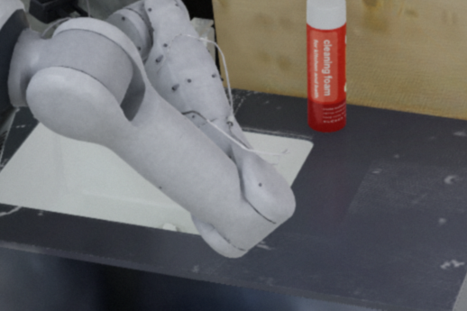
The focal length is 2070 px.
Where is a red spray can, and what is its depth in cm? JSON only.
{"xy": [325, 51], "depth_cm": 312.4}
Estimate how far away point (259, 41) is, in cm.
325.9
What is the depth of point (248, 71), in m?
3.303
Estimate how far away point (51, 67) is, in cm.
251.6
